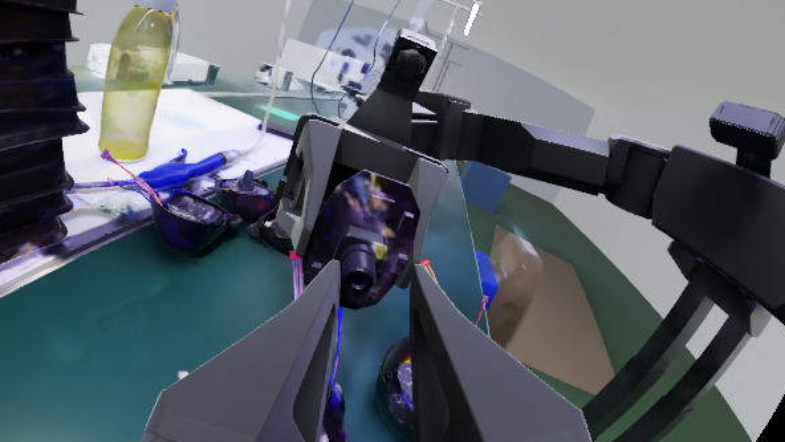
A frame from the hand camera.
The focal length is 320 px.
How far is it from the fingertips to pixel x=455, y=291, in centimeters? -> 34.7 cm.
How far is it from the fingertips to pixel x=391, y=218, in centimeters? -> 2.5 cm.
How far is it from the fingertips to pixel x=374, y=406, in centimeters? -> 16.9 cm.
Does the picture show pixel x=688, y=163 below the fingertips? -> No.
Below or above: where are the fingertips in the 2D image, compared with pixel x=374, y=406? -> Above.
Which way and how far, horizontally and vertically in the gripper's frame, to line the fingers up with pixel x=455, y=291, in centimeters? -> Right by 10.4 cm, down by 25.1 cm.
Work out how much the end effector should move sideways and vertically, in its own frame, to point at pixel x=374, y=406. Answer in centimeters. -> Left by 0.1 cm, down by 16.9 cm.
